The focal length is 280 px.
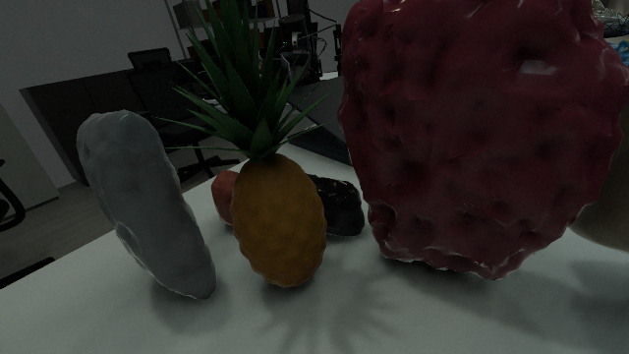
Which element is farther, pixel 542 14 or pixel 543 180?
pixel 543 180

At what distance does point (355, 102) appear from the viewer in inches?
7.88

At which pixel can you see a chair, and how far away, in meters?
(11, 195), 1.353 meters

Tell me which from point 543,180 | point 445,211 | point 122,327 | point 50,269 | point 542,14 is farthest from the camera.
point 50,269

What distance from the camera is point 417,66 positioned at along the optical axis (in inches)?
6.20

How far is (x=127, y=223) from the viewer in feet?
0.681

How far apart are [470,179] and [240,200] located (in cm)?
14.8

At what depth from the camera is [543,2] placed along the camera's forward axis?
0.123 meters

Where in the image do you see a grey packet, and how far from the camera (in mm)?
(113, 149), 183 mm

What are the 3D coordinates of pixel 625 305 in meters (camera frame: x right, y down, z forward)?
(0.207, 0.085, 0.187)

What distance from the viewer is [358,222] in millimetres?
292

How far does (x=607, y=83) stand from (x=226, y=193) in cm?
30.5

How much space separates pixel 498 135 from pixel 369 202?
0.345ft

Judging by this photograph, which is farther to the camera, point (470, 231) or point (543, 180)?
point (470, 231)

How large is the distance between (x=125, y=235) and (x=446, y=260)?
0.828 ft

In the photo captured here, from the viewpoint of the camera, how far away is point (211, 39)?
0.172m

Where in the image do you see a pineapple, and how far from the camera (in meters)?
(266, 190), 0.192 meters

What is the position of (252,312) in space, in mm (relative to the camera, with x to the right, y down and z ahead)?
(-52, 113, 234)

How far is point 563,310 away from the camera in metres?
0.191

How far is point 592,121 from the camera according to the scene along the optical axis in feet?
0.425
